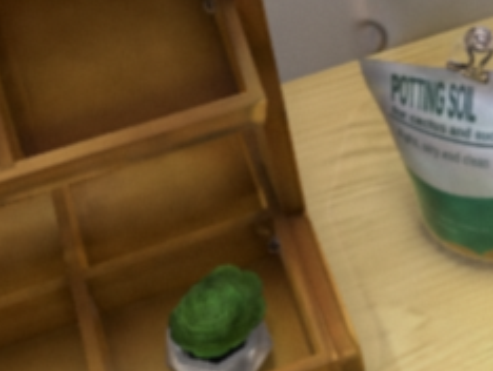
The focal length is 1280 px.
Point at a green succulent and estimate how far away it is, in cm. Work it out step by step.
Position in the image: (203, 350)
Opposite edges: (166, 337), (263, 321)
Size in the image = √((263 - 166)² + (337 - 321)²) = 98 px
Physical size ≈ 5.9 cm
Distance from the camera = focal length · physical size / size in the image = 1280 · 5.9 / 98 = 77.1 cm
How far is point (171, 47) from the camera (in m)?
0.733
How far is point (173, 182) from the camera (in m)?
0.917
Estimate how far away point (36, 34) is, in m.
0.724
